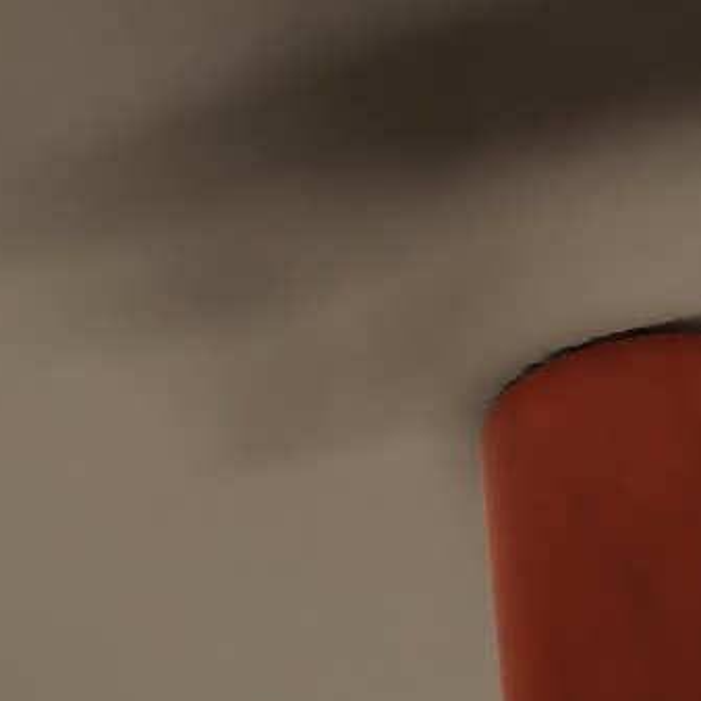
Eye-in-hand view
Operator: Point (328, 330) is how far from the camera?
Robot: Looks like 16.8 centimetres.
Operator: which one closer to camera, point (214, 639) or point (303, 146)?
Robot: point (303, 146)
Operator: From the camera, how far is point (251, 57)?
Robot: Approximately 13.8 centimetres.
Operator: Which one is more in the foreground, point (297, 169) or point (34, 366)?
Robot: point (297, 169)
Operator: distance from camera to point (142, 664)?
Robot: The depth is 23.6 centimetres.
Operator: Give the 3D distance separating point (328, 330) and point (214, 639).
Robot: roughly 7.5 centimetres
